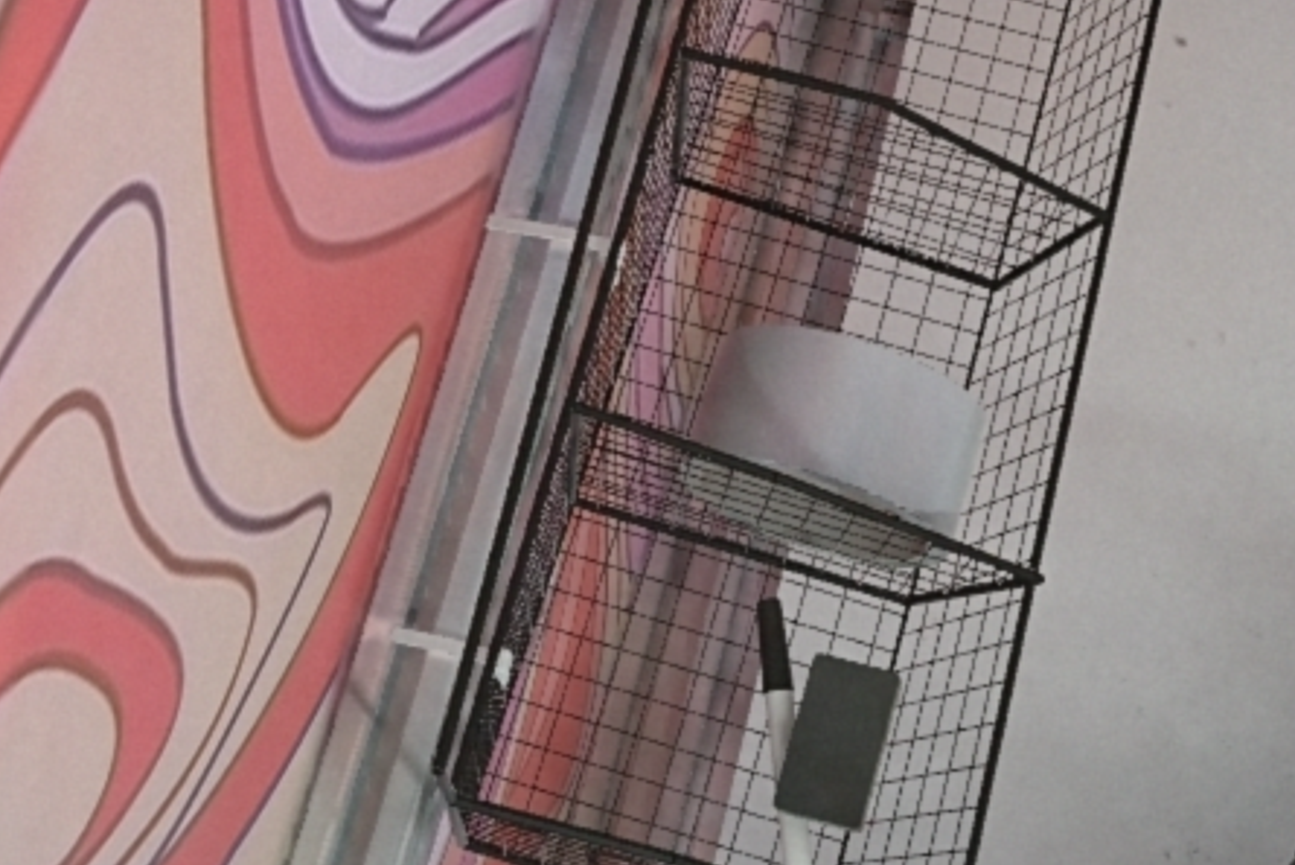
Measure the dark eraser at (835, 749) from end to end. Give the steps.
True size ≈ 5.0 cm
Opposite edges: (816, 821), (859, 664)
Size in the image = sqrt((859 - 816)^2 + (821 - 664)^2) = 163 px
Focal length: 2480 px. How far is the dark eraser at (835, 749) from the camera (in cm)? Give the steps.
Depth = focal length * true size / size in the image = 2480 * 5.0 / 163 = 76.1 cm
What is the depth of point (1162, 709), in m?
1.054
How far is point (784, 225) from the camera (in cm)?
119.6
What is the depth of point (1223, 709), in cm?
105.3
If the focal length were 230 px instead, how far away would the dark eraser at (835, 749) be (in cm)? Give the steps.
Depth = focal length * true size / size in the image = 230 * 5.0 / 163 = 7.1 cm
